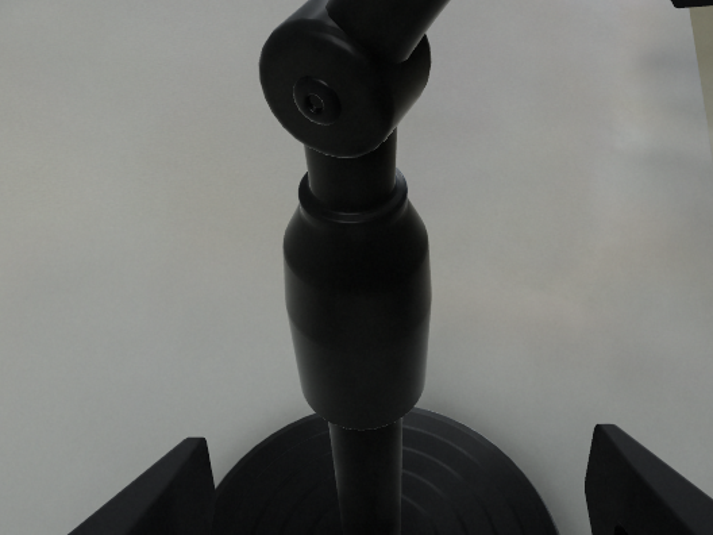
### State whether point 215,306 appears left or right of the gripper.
Hmm, left.

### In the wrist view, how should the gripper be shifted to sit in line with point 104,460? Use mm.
Correction is 100mm to the left and 94mm down.

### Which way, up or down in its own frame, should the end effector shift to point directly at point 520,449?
It's down in the gripper's frame.

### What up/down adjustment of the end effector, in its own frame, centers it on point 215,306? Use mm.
Move 72mm down.

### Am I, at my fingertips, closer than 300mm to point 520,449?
yes

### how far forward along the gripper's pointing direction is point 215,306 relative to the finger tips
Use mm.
159mm ahead.

